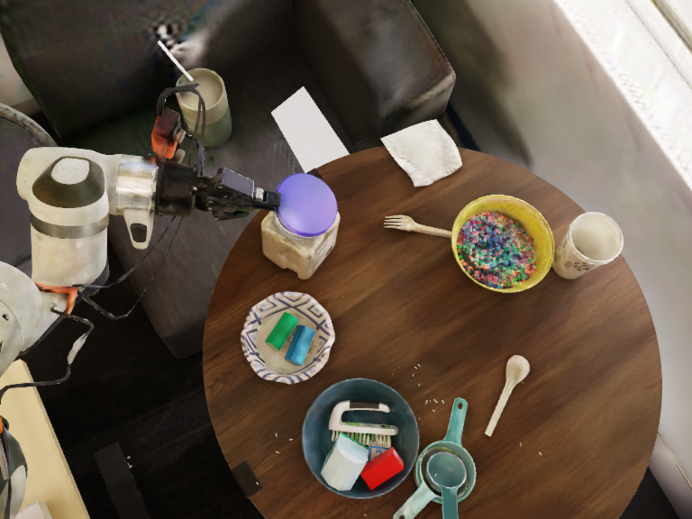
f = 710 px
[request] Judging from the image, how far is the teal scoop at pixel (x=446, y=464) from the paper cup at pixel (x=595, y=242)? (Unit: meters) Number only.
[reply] 0.5
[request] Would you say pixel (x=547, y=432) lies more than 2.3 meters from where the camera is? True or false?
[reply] False.
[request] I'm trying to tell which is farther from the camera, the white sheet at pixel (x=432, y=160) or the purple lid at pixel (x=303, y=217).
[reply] white sheet
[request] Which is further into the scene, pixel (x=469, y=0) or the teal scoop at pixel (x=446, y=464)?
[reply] pixel (x=469, y=0)
